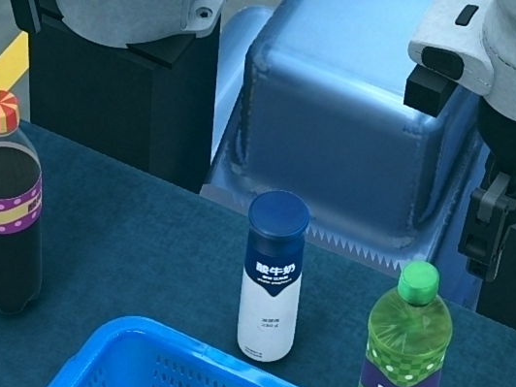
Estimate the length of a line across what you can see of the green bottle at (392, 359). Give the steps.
Actual span ~ 6.2 cm
Edges: (365, 353), (441, 371)
Apparent span = sqrt((441 - 365)**2 + (371 - 353)**2) = 78 px
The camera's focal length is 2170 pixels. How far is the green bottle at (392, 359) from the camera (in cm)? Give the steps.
Distance from the camera = focal length * actual span / apparent span = 2170 * 6.2 / 78 = 172.5 cm
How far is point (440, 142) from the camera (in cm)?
203.4
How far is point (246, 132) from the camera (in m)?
2.13
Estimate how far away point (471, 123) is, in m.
2.12
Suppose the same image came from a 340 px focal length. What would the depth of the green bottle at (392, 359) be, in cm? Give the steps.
Distance from the camera = focal length * actual span / apparent span = 340 * 6.2 / 78 = 27.0 cm
